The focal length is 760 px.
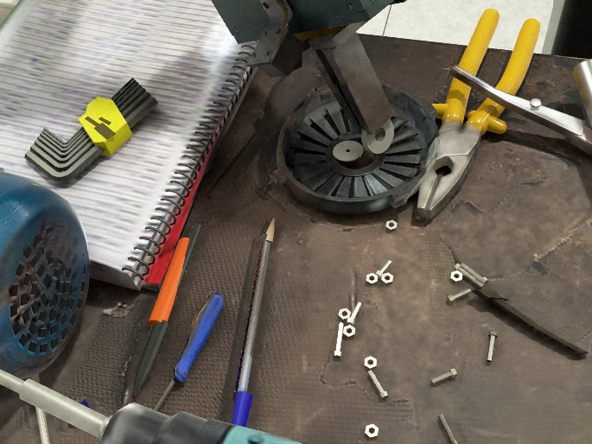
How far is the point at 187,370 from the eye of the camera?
17.85 inches

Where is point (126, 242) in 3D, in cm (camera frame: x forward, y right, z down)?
(48.2, -10.7, 1.3)

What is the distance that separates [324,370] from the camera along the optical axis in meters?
0.45

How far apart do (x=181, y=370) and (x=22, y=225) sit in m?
0.12

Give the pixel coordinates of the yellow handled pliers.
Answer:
(458, 156)

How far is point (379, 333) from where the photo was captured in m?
0.46

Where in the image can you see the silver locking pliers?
(545,117)

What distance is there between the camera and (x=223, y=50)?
1.926 ft

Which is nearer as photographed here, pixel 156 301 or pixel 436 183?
pixel 156 301

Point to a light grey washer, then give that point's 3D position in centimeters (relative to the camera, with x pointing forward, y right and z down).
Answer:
[376,146], at (51.9, 5.5, -5.2)

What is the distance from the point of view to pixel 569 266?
48.1cm

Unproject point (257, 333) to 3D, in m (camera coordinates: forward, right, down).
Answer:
(0.471, -0.024, 0.069)

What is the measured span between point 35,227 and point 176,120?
16.9 cm

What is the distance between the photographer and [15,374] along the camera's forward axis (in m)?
0.41

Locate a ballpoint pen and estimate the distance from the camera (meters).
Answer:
(248, 337), 0.462 meters

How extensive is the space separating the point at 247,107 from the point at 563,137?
23.4cm

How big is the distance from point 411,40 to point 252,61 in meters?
0.19

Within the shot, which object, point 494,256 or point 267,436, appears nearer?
point 267,436

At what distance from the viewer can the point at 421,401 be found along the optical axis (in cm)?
43.8

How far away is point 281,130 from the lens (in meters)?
0.54

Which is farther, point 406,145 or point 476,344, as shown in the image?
point 406,145
